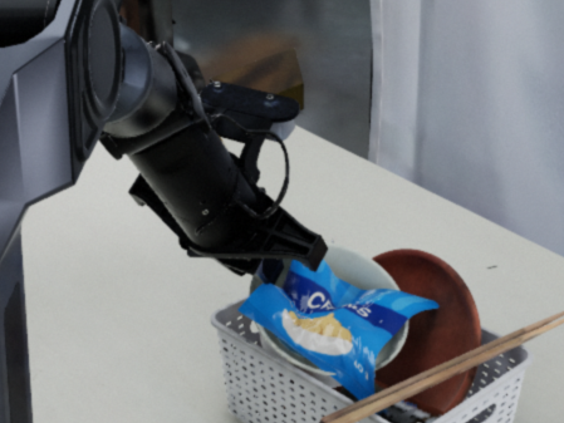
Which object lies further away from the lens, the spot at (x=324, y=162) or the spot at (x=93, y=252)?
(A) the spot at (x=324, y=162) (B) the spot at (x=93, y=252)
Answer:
A
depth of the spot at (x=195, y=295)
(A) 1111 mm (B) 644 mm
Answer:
A
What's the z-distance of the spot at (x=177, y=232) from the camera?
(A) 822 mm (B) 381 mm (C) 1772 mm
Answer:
A
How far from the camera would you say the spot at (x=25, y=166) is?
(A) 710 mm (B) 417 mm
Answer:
B
